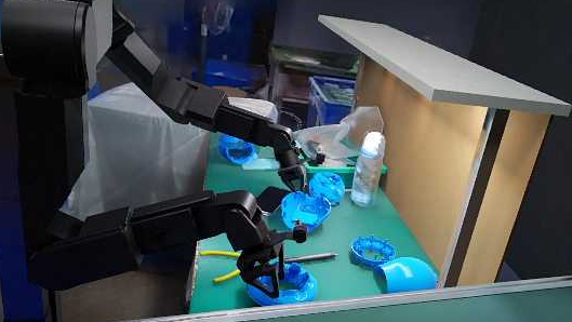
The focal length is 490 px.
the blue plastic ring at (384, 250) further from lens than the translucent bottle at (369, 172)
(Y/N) N
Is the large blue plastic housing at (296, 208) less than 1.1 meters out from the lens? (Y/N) N
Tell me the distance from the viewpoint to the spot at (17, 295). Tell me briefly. 1.08 meters.
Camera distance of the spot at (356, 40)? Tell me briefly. Approximately 1.28 meters.
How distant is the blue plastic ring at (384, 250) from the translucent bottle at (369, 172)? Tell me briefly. 0.28 meters or so.
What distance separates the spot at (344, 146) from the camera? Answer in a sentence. That's 1.62 meters.
